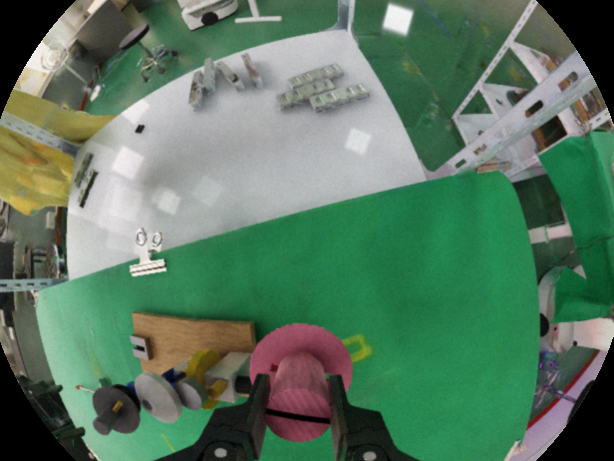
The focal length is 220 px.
Operator: Could you work out the distance between the bobbin at pixel (299,373) and the spindle at pixel (114,395)? Reply in plain English.
Robot: They're about 6.1 inches apart.
Operator: how far apart the light grey disc at pixel (154,402) and the spot at pixel (155,332)
Reply in plain English.
Robot: ~5.8 inches
Operator: Please estimate how far the silver binder clip at pixel (150,266) lies from the spot at pixel (439,141). Reply in plain English.
Robot: Looks like 56.2 inches.
Operator: Quick one: the light grey disc at pixel (154,402) nearer the lens than the silver binder clip at pixel (150,266)? (yes/no)
Robot: Yes
